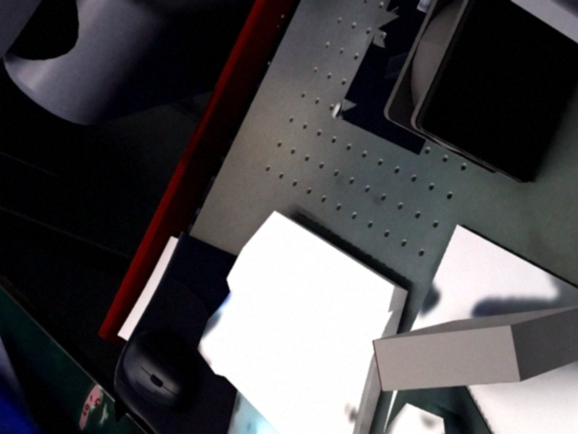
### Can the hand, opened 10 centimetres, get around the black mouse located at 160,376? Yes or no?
Yes.

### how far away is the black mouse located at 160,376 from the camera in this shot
133.4 centimetres.

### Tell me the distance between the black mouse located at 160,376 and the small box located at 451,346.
42.5 centimetres.

